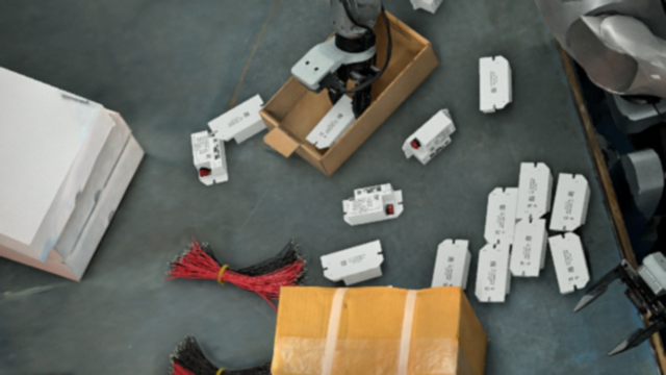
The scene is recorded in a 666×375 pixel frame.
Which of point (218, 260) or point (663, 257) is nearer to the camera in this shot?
point (663, 257)

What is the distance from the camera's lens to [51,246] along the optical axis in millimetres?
2986

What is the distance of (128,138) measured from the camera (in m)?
3.101

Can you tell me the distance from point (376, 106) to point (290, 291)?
352 mm

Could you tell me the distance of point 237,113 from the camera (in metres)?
3.110

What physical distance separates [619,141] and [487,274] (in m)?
1.013

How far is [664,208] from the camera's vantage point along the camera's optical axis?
3.048 m

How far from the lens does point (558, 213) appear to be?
9.541 feet

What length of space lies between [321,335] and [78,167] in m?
0.460

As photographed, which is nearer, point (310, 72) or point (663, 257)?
point (663, 257)

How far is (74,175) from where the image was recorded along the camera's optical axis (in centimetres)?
299.1

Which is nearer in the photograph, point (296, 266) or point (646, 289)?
point (646, 289)

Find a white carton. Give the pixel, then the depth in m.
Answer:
(121, 133), 3.081 m

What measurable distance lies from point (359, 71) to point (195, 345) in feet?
1.420

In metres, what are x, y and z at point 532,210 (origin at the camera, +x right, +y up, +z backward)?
(0.265, -0.031, -2.919)

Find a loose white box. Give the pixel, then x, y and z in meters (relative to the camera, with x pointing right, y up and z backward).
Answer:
(496, 82), at (0.225, 0.144, -3.024)

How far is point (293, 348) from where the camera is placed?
2757 millimetres

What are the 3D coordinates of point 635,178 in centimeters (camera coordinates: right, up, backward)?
(41.6, 1.2, -302.9)

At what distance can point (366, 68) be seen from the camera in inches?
117.48
